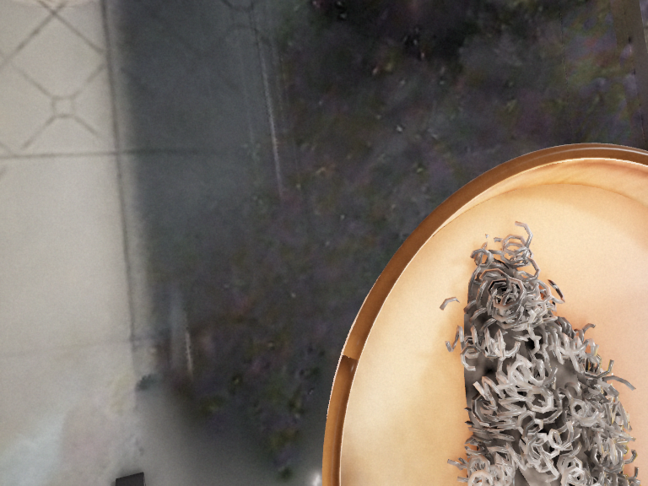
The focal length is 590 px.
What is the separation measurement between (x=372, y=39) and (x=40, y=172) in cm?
61.7

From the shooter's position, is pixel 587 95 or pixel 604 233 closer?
pixel 604 233

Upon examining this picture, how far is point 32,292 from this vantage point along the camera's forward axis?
898 mm

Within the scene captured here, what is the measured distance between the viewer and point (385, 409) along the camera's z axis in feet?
0.39

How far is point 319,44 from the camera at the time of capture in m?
1.05

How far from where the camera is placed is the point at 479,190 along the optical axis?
11.2cm

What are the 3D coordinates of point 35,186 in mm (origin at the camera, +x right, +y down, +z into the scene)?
(-444, -88, 902)

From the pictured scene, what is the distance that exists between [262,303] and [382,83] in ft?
1.51

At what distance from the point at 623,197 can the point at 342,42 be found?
0.99 m

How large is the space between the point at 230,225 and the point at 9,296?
35.2 cm

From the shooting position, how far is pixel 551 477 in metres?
0.12

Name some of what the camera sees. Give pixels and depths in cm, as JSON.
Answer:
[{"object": "grey steel wool scrubber", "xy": [535, 407], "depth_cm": 11.6}]

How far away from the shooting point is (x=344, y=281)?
3.460 ft

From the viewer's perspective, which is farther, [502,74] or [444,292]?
[502,74]

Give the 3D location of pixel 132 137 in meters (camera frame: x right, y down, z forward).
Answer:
(-0.309, -0.171, 0.949)

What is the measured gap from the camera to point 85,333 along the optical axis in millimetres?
920

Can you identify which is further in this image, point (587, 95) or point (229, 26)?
point (587, 95)

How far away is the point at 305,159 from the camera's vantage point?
40.86 inches
